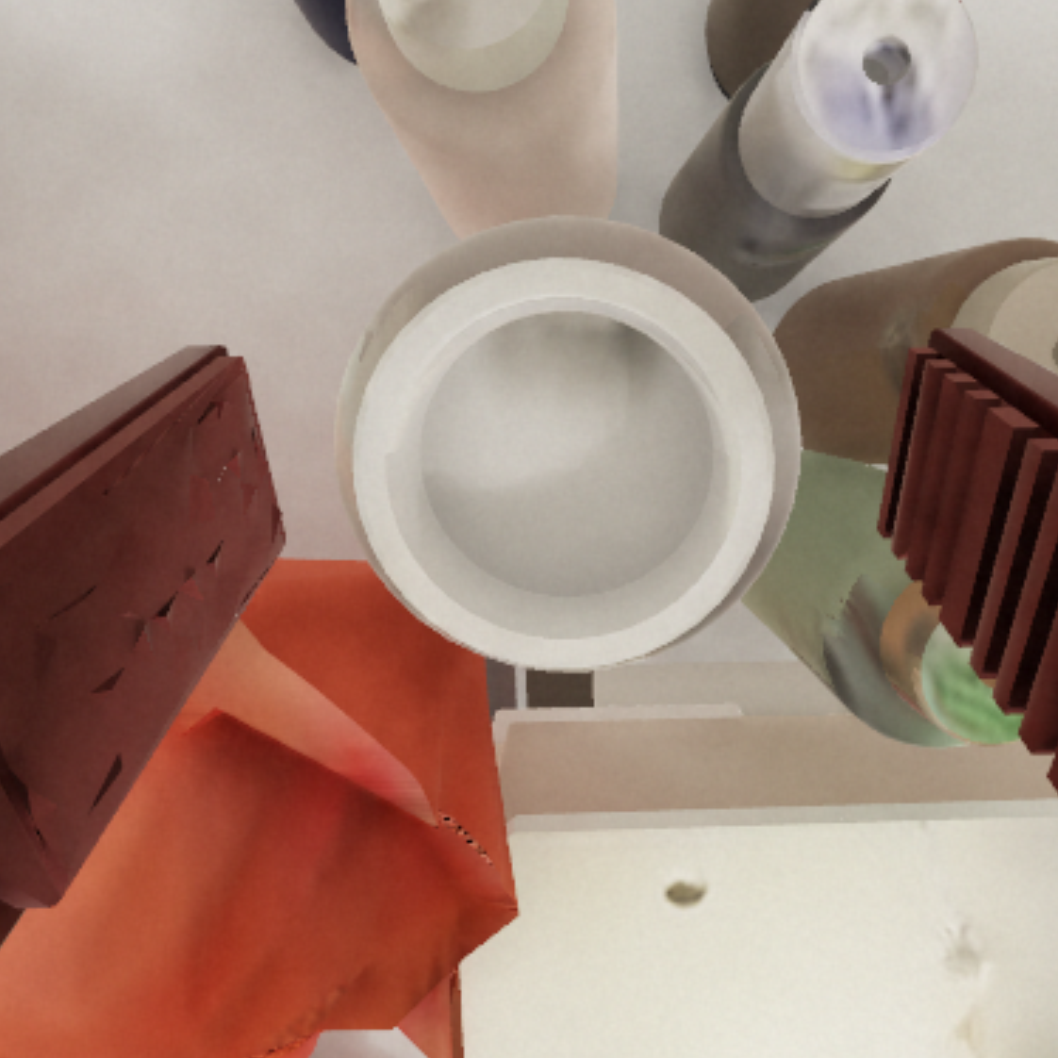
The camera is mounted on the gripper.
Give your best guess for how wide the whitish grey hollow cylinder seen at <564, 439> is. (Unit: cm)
roughly 6.0 centimetres

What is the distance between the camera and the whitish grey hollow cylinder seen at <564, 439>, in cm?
About 9.5 centimetres.

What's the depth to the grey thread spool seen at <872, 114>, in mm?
About 118 millimetres.

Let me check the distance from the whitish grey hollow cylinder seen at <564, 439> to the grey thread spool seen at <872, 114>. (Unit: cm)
Close to 7.2 centimetres.

